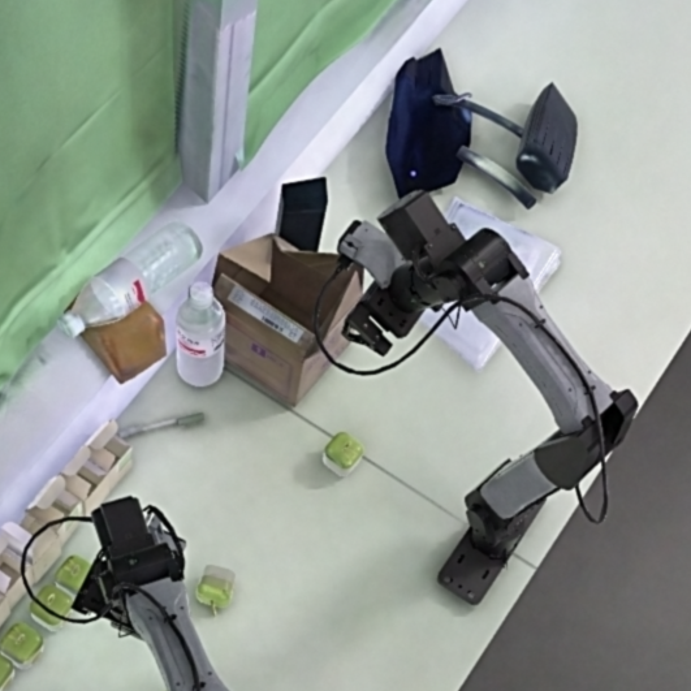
How far back from pixel column 309, row 642 is pixel column 556, row 544 along the optical axis, in metres?
=> 0.92 meters.
Checking: how far is pixel column 385, row 543 from my camera right now, in metres?
=> 2.12 meters.
Pixel column 94, row 586 or pixel column 669, row 448: which one is nearer the camera?
=> Pixel column 94, row 586.
Along the viewing direction, how far away is pixel column 536, row 573, in metres?
=> 2.93 meters.
